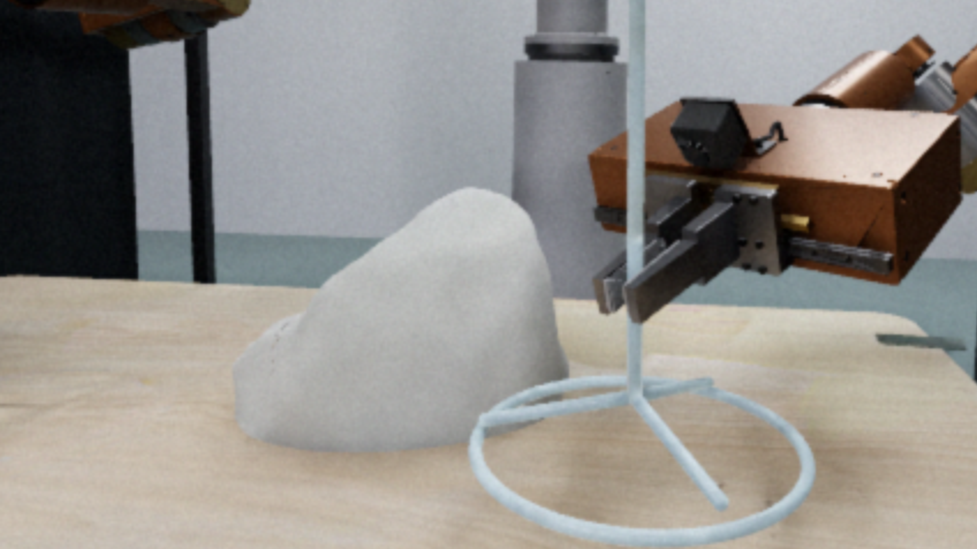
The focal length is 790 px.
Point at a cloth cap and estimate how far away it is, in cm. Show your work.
Location: (485, 275)
Edges: (264, 442), (546, 261)
Size in pixels = sqrt((546 - 264)^2 + (442 - 261)^2) = 335 px
True size ≈ 16.9 cm
Distance from the camera = focal length * true size / size in pixels = 790 * 16.9 / 335 = 39.9 cm
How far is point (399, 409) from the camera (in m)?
0.394
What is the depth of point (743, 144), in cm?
34.3
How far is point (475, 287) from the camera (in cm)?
42.1
